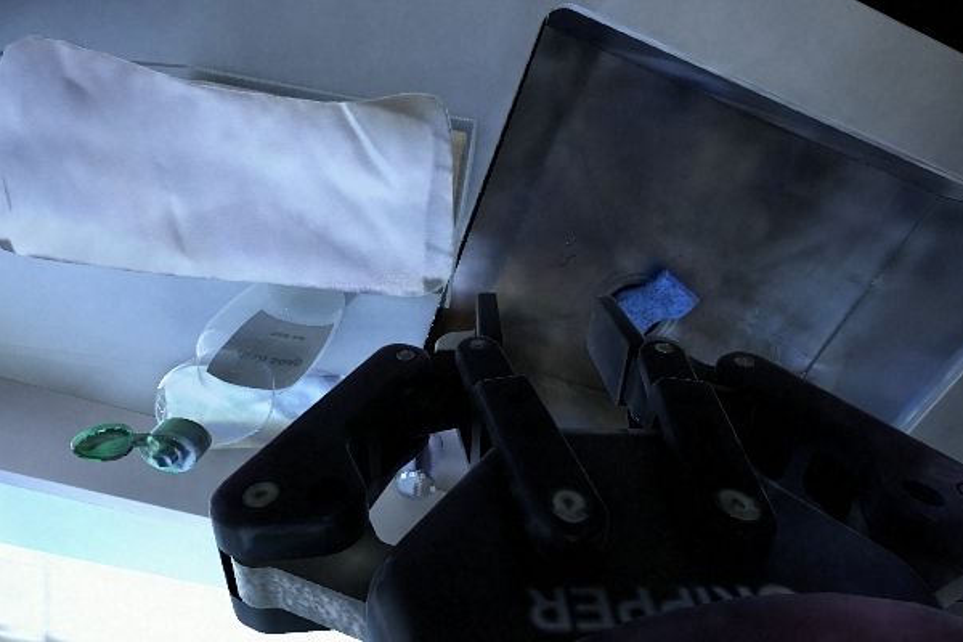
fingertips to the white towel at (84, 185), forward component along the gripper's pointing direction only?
101 mm ahead.
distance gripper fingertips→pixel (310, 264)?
It's 151 mm.
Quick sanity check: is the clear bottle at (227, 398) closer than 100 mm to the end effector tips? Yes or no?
No.
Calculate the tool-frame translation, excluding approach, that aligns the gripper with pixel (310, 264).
The sideways and vertical offset from the gripper's axis to pixel (310, 264) is 114 mm to the left and 11 mm down.
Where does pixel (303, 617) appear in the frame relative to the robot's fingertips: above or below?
In the frame, pixel (303, 617) is below the robot's fingertips.
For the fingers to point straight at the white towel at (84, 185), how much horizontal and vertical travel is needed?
Translate 223 mm to the left and 33 mm up.
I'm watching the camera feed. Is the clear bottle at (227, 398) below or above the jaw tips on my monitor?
In the picture, the clear bottle at (227, 398) is below the jaw tips.
